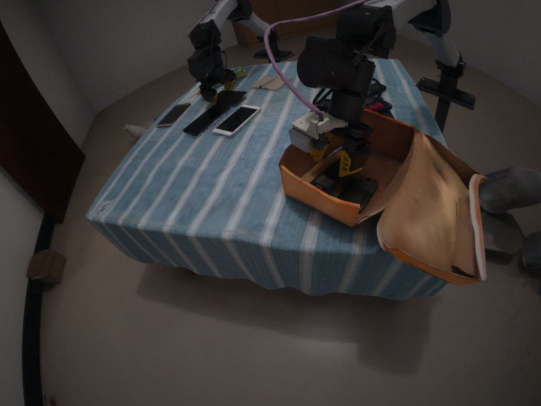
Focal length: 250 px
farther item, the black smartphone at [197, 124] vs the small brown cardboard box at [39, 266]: The small brown cardboard box
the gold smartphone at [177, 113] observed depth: 82 cm
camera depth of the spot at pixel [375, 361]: 61 cm
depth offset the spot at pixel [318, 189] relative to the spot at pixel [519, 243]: -24 cm
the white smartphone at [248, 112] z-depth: 71 cm
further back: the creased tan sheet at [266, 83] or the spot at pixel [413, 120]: The creased tan sheet at [266, 83]
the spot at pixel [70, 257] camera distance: 116 cm
